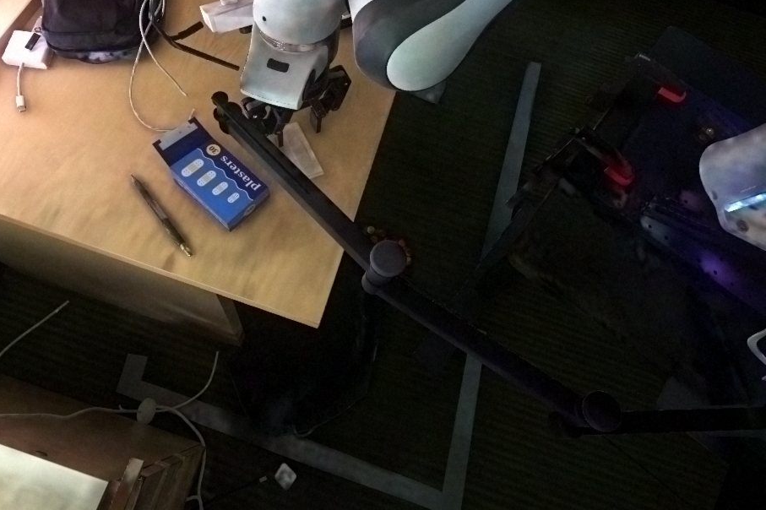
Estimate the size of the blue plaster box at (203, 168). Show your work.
Physical span: about 14.8 cm
Opposite edges: (165, 131), (251, 213)
Span in the image = sqrt((251 - 165)^2 + (213 - 131)^2) = 119 px
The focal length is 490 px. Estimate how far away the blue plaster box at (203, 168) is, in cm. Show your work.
Depth = focal length * physical span / span in the image = 490 * 14.8 / 119 = 60.9 cm
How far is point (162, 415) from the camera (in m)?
1.224
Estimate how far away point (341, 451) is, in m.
1.236
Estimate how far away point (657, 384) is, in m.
1.393
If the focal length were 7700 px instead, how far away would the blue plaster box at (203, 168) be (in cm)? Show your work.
Depth = focal length * physical span / span in the image = 7700 * 14.8 / 119 = 957.6 cm
